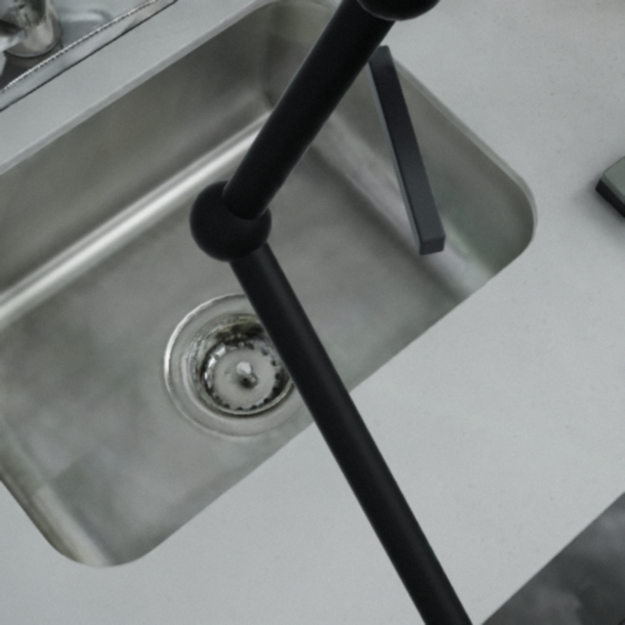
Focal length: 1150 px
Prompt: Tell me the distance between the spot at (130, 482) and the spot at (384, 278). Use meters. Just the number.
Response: 0.251

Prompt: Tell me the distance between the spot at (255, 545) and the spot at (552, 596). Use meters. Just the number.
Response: 0.958

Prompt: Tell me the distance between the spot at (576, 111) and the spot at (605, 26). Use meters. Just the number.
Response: 0.079

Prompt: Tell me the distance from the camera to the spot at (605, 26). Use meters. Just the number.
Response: 0.820

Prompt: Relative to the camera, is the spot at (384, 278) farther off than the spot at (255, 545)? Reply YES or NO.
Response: YES

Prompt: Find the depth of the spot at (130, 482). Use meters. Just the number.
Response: 0.823

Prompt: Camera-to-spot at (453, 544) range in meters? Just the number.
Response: 0.659

